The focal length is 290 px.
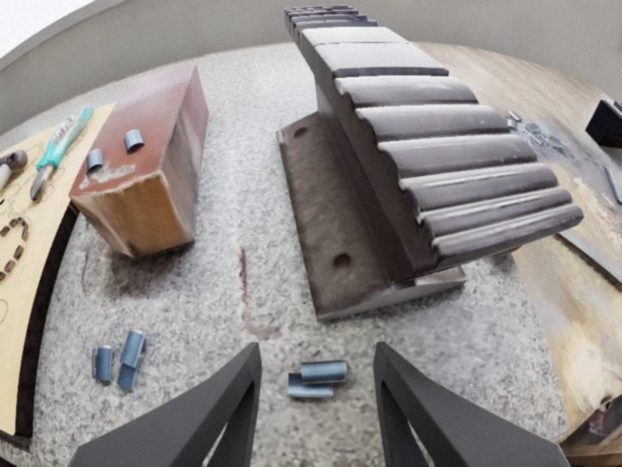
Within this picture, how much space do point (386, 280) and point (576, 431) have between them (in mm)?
1572

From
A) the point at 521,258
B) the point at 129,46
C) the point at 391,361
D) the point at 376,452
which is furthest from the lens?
the point at 129,46

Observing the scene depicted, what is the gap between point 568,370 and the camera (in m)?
0.152

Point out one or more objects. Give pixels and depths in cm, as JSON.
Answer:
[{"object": "red brown block", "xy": [147, 204], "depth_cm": 15.9}, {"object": "teal handled pliers", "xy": [57, 152], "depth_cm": 24.1}, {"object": "grey grooved anvil", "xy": [356, 168], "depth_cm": 17.6}]

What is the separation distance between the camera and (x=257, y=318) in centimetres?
16.6

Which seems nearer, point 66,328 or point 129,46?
point 66,328

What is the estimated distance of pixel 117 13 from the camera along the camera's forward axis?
0.461 metres

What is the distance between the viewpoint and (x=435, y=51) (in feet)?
1.674

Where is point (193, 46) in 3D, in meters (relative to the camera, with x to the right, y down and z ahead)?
(-0.297, -0.474, 0.596)

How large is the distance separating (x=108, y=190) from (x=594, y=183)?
21.02 inches

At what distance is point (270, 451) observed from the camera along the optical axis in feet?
0.396

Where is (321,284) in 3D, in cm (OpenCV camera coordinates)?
(0.6, 3.0, 16.9)

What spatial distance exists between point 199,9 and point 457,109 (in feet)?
2.382

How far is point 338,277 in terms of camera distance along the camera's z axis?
0.167 m

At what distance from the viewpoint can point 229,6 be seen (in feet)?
1.738

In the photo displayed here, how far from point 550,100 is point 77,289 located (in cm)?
77.3

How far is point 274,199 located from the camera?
0.220 metres

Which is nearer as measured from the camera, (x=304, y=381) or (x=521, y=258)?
(x=304, y=381)
